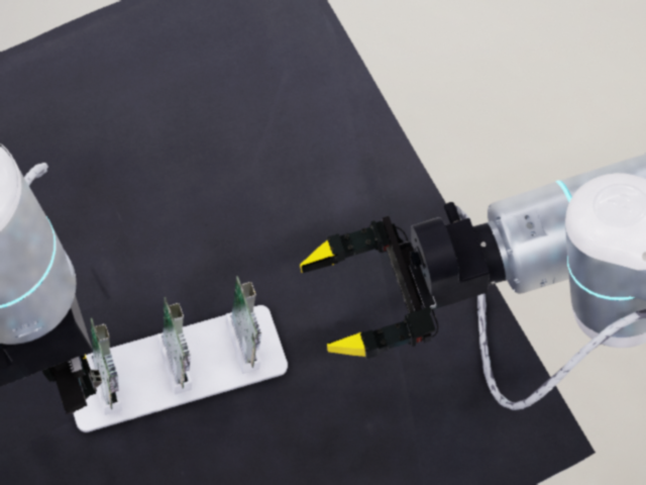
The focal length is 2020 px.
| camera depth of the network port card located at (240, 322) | 2.06 meters. |
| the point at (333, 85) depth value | 2.26 meters. |
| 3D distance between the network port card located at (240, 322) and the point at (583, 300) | 0.35 meters. |
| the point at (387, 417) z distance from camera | 2.11 meters. |
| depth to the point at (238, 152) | 2.21 meters. |
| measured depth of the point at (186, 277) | 2.15 meters. |
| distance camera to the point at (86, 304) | 2.13 meters. |
